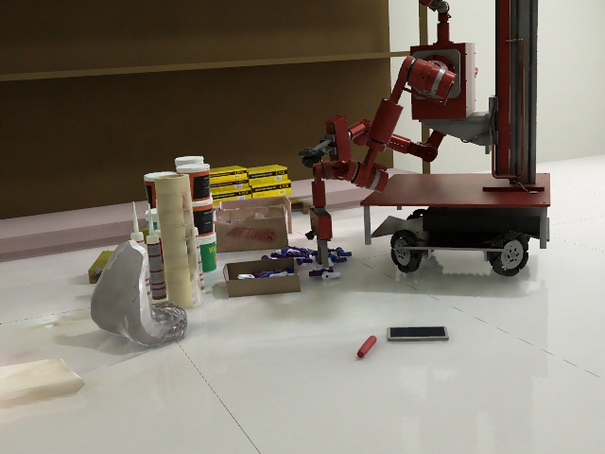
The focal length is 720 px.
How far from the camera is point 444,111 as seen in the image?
2.231 m

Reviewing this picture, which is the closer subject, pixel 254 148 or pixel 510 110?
pixel 510 110

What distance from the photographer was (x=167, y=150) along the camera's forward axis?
3473 millimetres

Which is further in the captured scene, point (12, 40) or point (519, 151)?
point (12, 40)

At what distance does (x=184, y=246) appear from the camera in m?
2.142

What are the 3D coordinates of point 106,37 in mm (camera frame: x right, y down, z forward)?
(-885, -855, 3264)

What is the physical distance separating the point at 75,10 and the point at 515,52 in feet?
6.421

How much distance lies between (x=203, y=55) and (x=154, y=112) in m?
0.362

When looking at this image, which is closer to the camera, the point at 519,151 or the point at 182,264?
the point at 182,264

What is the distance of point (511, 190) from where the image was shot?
2288 mm

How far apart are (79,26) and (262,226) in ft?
4.220

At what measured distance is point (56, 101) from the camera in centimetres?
322.5

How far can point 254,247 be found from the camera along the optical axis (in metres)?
2.812

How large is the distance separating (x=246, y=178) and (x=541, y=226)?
60.79 inches

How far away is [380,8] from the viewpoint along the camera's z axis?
149.95 inches

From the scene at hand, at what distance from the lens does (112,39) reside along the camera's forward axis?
327.7cm

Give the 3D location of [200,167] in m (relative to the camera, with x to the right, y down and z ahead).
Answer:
(-0.345, -0.200, 2.455)
